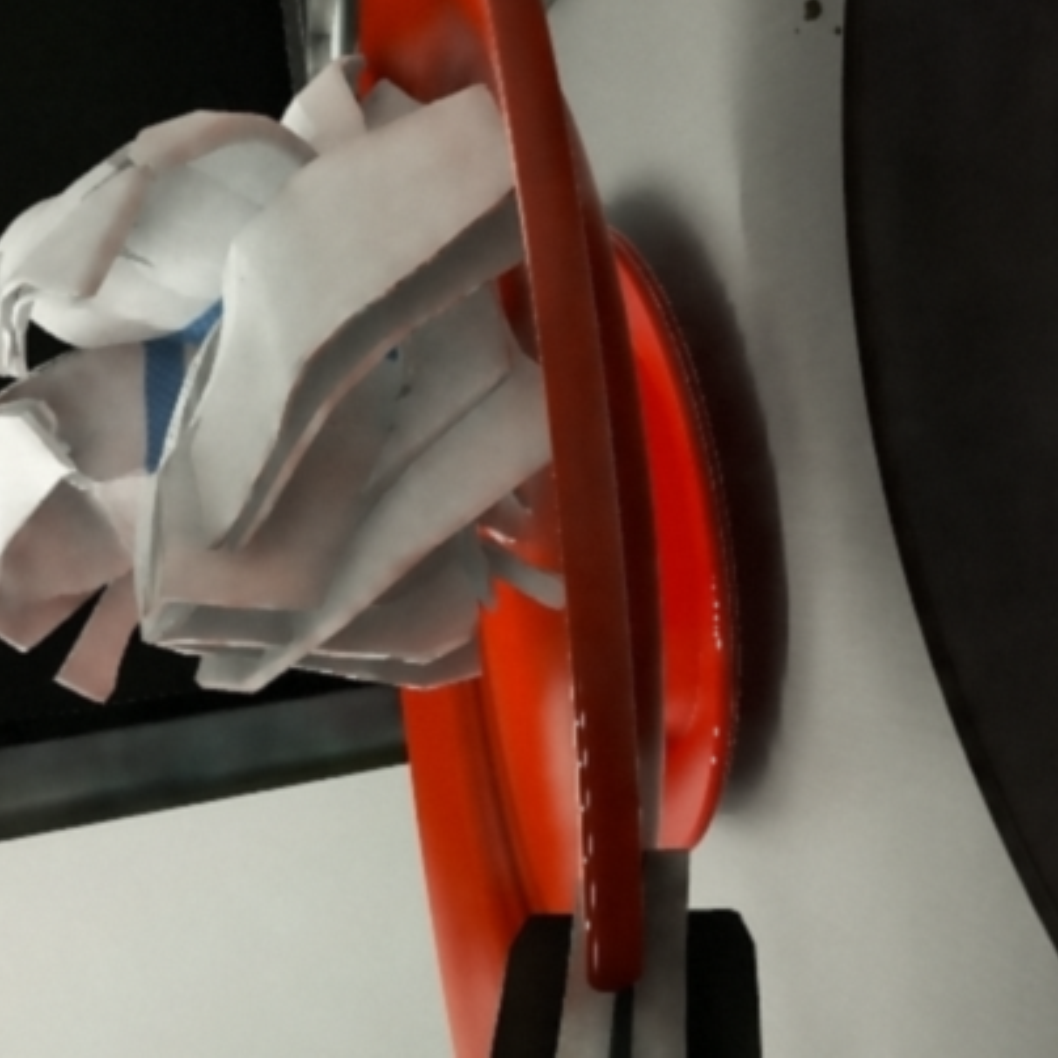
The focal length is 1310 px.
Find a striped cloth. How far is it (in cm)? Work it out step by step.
Location: (346, 443)
Endpoints: (219, 113), (278, 675)
Size in the image = sqrt((278 - 219)^2 + (675 - 113)^2) = 565 px
True size ≈ 8.3 cm
Distance = focal length * true size / size in the image = 1310 * 8.3 / 565 = 19.2 cm
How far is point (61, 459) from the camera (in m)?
0.23
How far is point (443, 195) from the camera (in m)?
0.17
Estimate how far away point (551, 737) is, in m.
0.24
